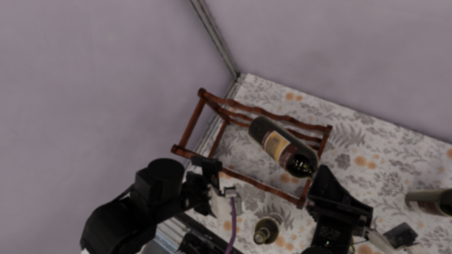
### Work out which of the brown wooden wine rack at pixel x=203, y=97 and the green wine bottle at pixel x=279, y=138 is closer to the camera.
A: the green wine bottle B: the brown wooden wine rack
A

### With the gripper opened to 140 millimeters, will the green wine bottle at pixel x=279, y=138 fit between the fingers?
A: No B: Yes
B

